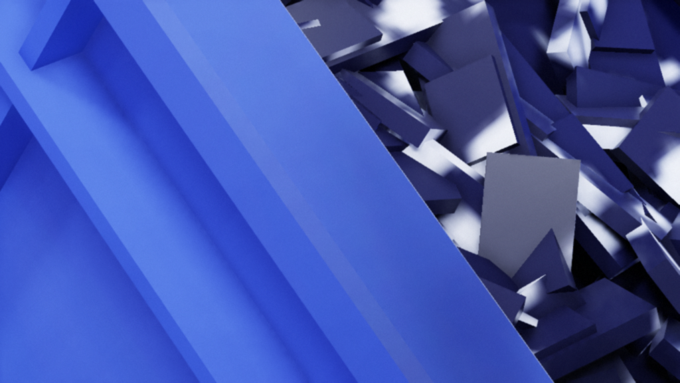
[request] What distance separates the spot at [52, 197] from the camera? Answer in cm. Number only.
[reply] 38.2
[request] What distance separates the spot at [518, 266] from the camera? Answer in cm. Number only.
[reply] 44.9
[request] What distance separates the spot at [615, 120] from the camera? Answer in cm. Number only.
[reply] 48.3
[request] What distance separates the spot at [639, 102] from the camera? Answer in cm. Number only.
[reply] 49.5
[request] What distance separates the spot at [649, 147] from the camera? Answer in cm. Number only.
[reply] 48.2
